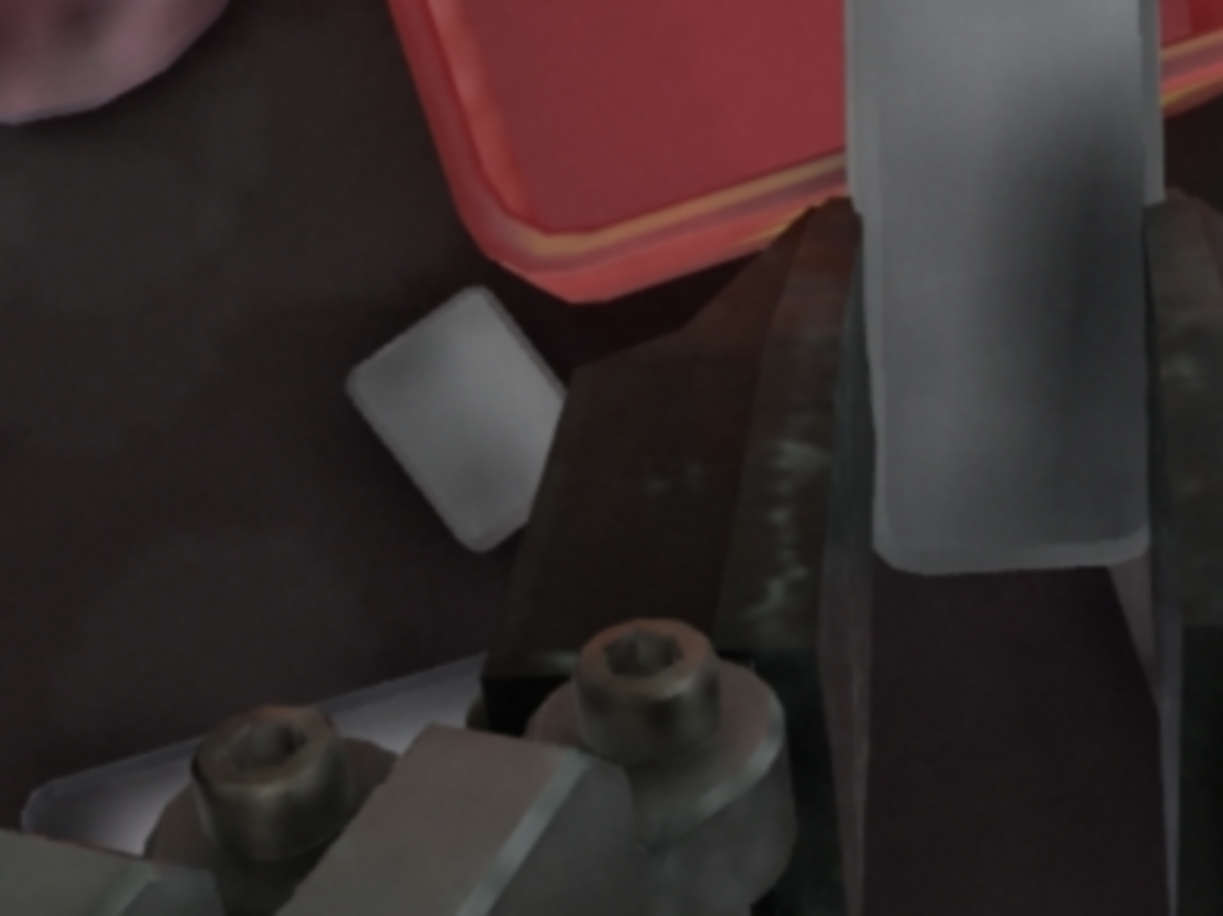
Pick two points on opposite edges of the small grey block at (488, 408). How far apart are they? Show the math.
Physical size ≈ 1.7 cm
Endpoints: (406, 470), (547, 365)
Size in the image = √((547 - 406)² + (470 - 365)²) = 176 px
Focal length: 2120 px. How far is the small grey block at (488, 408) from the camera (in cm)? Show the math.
Depth = focal length · physical size / size in the image = 2120 · 1.7 / 176 = 20.5 cm
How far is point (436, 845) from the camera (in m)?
0.06
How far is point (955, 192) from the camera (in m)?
0.13
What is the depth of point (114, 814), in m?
0.19
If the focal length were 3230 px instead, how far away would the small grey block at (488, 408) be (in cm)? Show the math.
Depth = focal length · physical size / size in the image = 3230 · 1.7 / 176 = 31.2 cm
